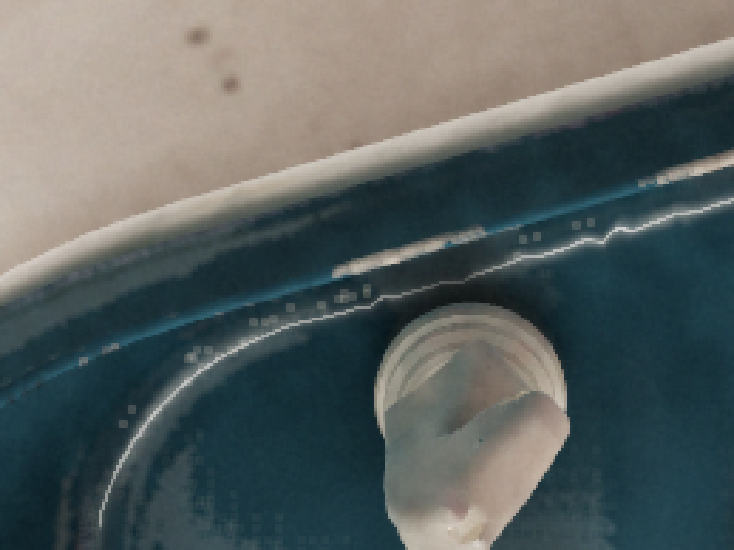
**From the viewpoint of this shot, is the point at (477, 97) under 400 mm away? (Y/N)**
Y

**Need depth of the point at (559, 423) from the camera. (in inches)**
~6.2 in

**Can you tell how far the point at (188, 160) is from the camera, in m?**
~0.184 m

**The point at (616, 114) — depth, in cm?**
~11.3 cm

